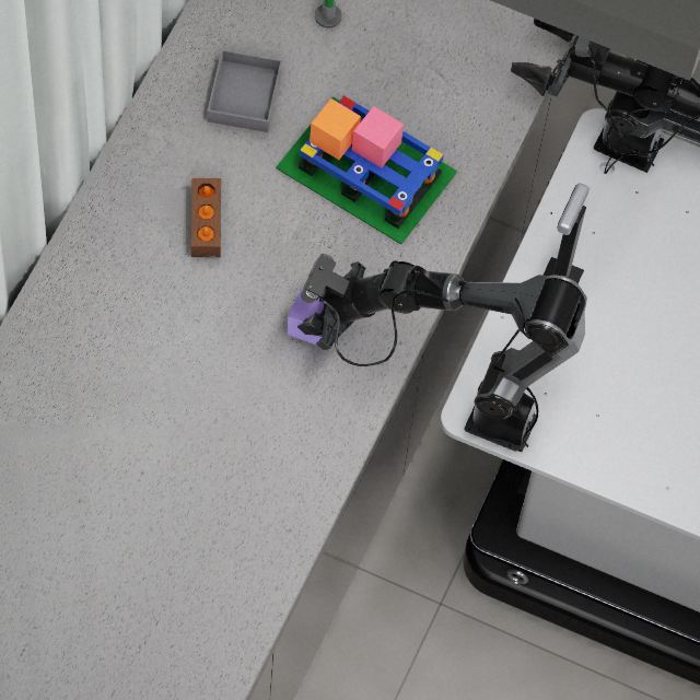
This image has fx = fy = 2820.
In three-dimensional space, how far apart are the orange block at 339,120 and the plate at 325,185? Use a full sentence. The vector from the orange block at 339,120 to the plate at 325,185 has a length of 13 centimetres.
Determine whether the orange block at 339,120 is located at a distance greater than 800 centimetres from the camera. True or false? False.
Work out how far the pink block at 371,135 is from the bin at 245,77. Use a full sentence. A string stretched from the pink block at 371,135 to the bin at 245,77 would measure 30 centimetres.
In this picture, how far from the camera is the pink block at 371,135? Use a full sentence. The camera sees the pink block at 371,135 at a depth of 456 centimetres.
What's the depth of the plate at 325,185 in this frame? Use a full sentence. From where the picture was taken, the plate at 325,185 is about 465 centimetres away.
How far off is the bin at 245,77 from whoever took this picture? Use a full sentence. Along the camera's viewing axis, the bin at 245,77 is 474 centimetres out.
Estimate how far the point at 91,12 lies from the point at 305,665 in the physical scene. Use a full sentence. Measured in 3D, the distance from the point at 305,665 to the point at 91,12 is 131 centimetres.
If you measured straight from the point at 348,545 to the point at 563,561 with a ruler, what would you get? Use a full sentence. Going straight from the point at 348,545 to the point at 563,561 covers 48 centimetres.
